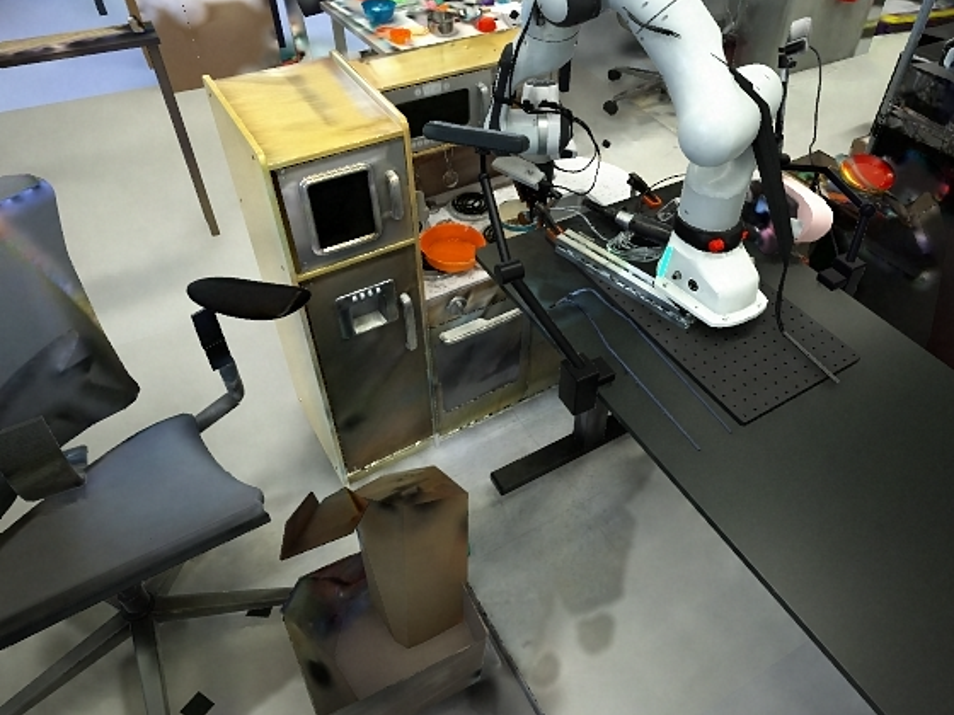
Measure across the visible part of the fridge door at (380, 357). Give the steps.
True span ≈ 25.2 cm
Edge pixels: (323, 372), (424, 347)
Span in pixels = √((424 − 323)² + (372 − 347)²) = 104 px
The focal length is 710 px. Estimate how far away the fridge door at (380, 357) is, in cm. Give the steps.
Distance from the camera = focal length × true span / span in pixels = 710 × 25.2 / 104 = 172.0 cm
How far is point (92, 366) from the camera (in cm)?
137.5
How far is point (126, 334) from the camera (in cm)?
233.5
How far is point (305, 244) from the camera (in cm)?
140.1
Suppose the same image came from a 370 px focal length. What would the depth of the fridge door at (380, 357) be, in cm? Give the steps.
Distance from the camera = focal length × true span / span in pixels = 370 × 25.2 / 104 = 89.7 cm
